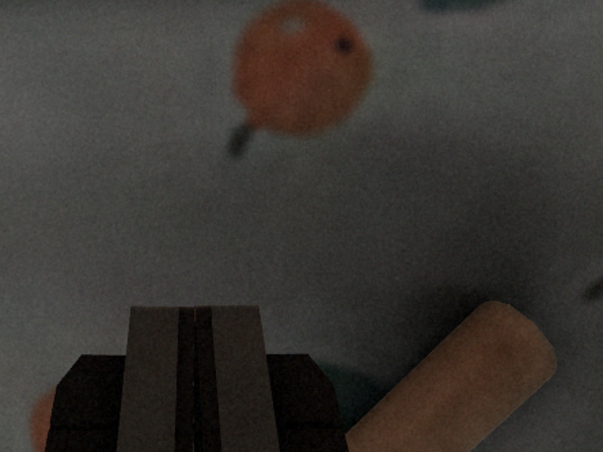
1. Give me the depth of the wooden dowel at (421,424). Give it in inches. No need to be exact. Format: JSON
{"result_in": 7}
2. Let me check the distance from the spot at pixel (470,239) to the spot at pixel (332,437). Give it in inches. No need to be exact. Format: JSON
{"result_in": 4}
3. Where along the depth axis is the spot at pixel (243,373), counting from the camera (inches)? No need to be exact. Format: JSON
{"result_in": 4}
